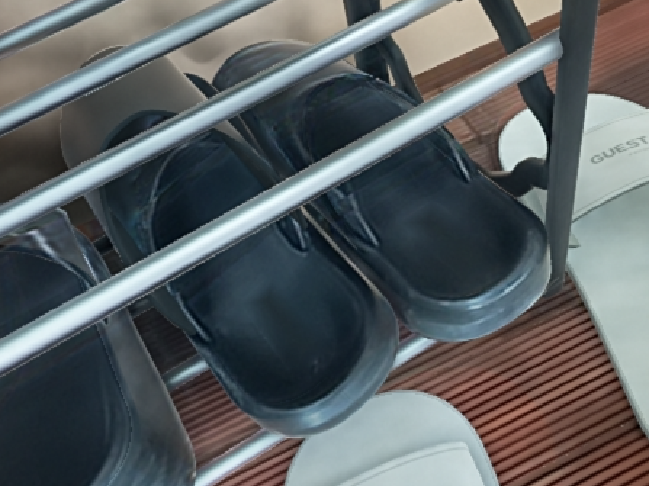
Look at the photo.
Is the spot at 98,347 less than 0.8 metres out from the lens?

Yes.

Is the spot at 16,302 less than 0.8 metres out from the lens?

Yes.

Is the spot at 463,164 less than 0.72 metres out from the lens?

Yes.

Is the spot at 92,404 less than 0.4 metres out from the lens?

Yes.

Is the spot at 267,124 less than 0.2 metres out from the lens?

No.

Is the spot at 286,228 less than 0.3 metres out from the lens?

No.

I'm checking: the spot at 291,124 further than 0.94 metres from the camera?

No.

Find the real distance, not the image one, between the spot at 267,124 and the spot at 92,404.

0.185 metres.

